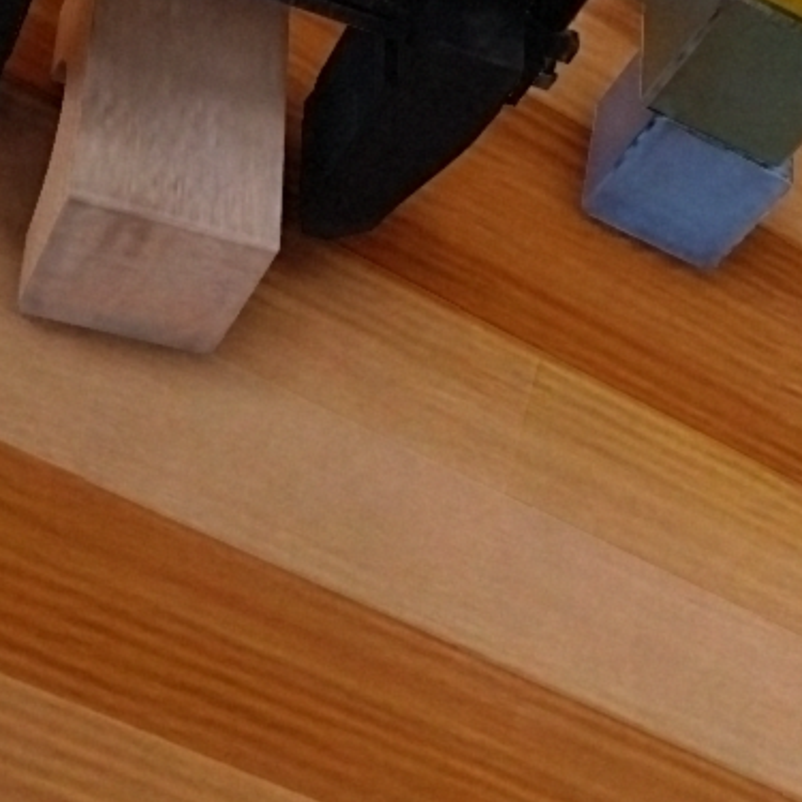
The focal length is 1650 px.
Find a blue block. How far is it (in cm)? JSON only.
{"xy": [704, 191], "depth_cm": 30.3}
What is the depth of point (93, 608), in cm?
22.0
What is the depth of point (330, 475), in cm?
25.1
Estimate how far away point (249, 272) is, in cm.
23.3
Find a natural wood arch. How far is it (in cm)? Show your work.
Location: (137, 257)
Edges: (55, 133), (282, 167)
Apparent size = √((282 - 55)² + (167 - 133)²) = 230 px
Physical size ≈ 3.2 cm
Distance from the camera = focal length × physical size / apparent size = 1650 × 3.2 / 230 = 23.0 cm
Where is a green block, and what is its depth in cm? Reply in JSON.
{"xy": [753, 95], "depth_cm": 28.4}
